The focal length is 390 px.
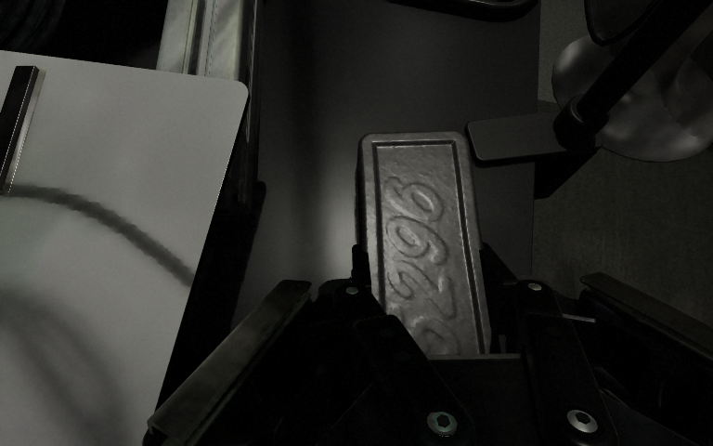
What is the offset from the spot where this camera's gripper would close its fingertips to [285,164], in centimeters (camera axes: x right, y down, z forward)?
(-6.8, -4.9, 5.1)

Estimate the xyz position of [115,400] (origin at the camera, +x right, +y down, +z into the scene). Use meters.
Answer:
(-0.079, 0.058, 0.126)

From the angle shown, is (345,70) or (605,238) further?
(605,238)

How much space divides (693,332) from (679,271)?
1410 millimetres

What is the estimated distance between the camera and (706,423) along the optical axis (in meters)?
0.08

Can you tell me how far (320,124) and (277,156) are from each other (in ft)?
0.11

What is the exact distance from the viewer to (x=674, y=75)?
4.245 ft

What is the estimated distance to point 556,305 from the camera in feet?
0.37

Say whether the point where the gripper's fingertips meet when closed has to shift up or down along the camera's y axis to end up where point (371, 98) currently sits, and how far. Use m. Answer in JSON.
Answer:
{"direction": "up", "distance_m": 0.092}

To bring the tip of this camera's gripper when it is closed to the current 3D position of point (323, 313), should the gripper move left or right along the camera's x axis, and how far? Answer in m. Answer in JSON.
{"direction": "left", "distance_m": 0.037}

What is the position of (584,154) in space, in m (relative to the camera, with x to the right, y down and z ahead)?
(0.133, -0.040, 0.226)

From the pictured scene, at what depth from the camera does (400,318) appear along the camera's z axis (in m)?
0.15

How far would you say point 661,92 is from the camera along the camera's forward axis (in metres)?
1.33

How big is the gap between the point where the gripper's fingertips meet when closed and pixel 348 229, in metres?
0.05

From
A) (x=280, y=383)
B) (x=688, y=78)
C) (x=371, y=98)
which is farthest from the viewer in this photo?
(x=688, y=78)

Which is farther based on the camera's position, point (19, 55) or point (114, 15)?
point (114, 15)

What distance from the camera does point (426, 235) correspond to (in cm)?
15.9

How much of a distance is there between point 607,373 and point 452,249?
0.07 m

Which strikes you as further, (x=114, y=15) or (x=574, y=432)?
(x=114, y=15)

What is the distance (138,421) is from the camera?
0.12m

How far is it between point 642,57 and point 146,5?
0.932ft

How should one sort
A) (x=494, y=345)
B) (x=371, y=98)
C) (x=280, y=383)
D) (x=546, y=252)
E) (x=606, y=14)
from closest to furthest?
(x=280, y=383), (x=494, y=345), (x=371, y=98), (x=546, y=252), (x=606, y=14)

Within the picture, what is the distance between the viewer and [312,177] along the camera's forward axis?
218 millimetres

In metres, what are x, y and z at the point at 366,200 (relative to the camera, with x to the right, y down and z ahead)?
(0.004, -0.010, 0.164)

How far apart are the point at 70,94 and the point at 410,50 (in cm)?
19.1

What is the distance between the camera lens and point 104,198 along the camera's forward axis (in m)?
0.15
